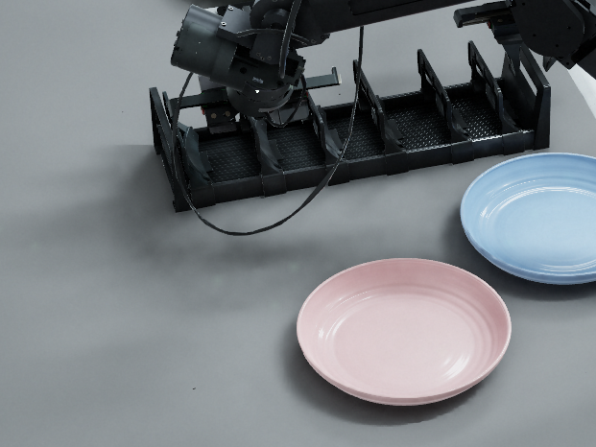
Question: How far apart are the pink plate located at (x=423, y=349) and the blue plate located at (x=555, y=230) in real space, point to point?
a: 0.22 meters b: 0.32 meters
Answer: a

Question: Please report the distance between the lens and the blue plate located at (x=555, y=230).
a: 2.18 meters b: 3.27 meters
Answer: a

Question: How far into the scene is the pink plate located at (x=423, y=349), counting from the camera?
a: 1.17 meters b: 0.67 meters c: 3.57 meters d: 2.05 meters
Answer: d

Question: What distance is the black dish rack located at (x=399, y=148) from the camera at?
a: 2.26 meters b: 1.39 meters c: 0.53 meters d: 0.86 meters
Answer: a

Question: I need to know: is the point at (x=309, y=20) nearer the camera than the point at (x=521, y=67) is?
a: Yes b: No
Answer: a

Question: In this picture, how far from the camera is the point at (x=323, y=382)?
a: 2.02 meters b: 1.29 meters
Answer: a

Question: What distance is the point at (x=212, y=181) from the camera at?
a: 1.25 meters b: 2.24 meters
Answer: b

